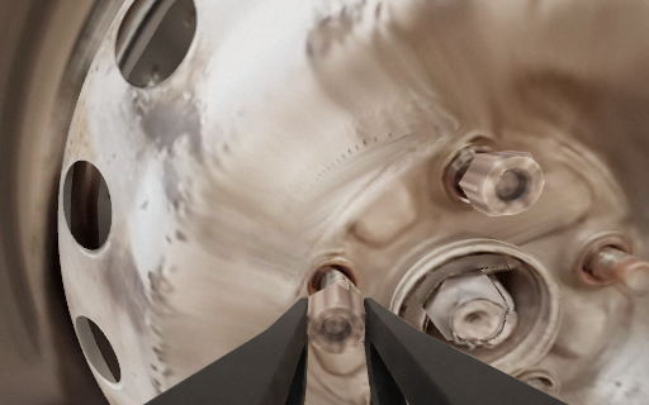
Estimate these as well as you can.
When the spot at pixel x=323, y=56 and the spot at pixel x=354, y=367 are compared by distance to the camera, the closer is the spot at pixel x=323, y=56.
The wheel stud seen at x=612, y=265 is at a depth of 10.5 centimeters.
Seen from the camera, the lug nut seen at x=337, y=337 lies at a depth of 9.0 centimeters.
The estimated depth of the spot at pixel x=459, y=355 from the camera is 4.8 centimeters.
